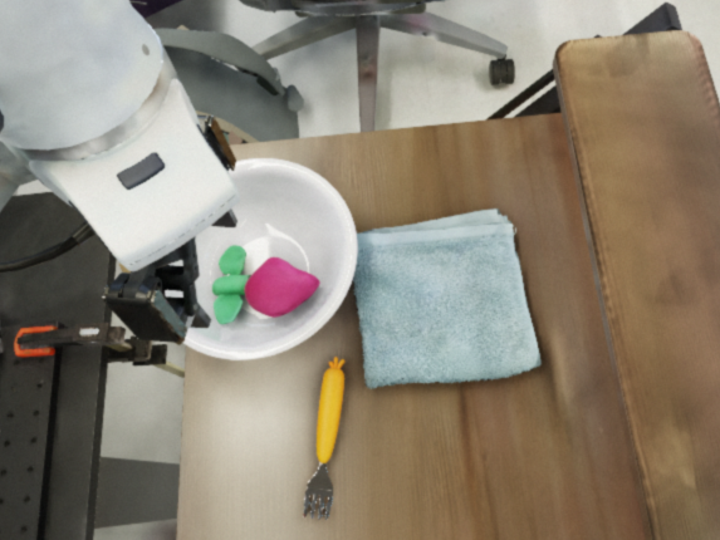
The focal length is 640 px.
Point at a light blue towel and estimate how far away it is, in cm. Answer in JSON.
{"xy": [464, 330], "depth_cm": 63.3}
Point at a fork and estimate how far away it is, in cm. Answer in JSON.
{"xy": [327, 421], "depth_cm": 61.4}
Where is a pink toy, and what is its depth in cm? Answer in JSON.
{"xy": [272, 289], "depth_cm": 63.6}
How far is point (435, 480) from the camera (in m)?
0.604
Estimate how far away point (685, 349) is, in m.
0.507
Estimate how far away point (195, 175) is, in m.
0.297
